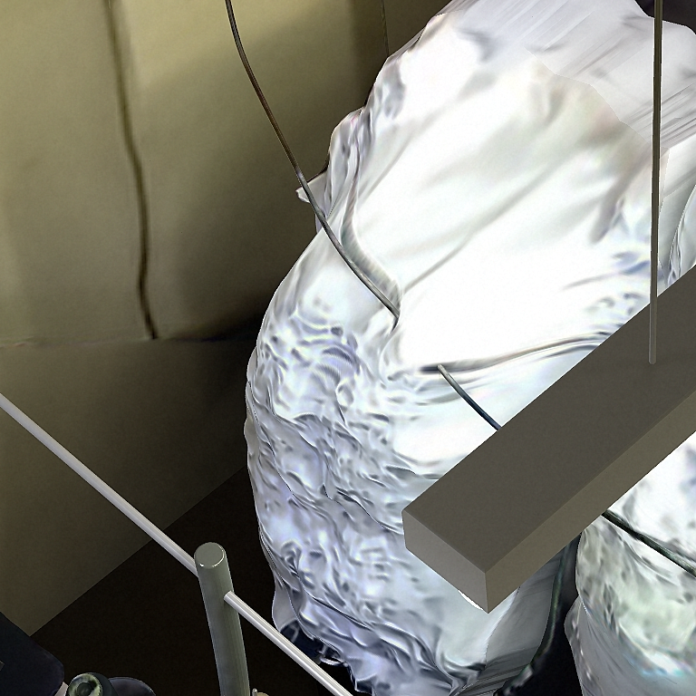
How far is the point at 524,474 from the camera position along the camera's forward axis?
0.99 metres

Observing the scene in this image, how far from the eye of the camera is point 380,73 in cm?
253.3

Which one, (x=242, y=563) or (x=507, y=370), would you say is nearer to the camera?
(x=507, y=370)

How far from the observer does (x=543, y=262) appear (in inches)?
90.20

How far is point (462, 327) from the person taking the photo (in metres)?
2.28

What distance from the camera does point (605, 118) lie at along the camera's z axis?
2.36 meters

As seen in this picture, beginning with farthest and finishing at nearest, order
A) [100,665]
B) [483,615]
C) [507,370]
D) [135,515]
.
[100,665] > [483,615] > [507,370] > [135,515]

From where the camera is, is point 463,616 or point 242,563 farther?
point 242,563

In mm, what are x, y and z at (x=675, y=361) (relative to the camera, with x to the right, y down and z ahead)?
(145, 6, 1021)

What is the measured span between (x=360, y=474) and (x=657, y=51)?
151.6 centimetres

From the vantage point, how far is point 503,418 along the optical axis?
7.632 ft

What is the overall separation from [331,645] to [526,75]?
69.1cm

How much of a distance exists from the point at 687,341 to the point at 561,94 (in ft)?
4.60

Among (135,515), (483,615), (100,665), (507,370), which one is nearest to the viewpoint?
(135,515)

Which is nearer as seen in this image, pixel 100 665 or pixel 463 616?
pixel 463 616

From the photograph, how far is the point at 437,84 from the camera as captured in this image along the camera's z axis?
247.6 cm

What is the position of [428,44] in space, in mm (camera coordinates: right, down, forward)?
(86, -326, 2479)

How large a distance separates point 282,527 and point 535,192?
50.2 centimetres

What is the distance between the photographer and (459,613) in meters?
2.46

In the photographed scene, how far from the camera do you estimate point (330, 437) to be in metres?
2.40

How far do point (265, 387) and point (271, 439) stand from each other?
0.07 meters

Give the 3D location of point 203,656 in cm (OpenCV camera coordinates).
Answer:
(-20.6, 44.0, 328.5)

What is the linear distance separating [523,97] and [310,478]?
46.6cm
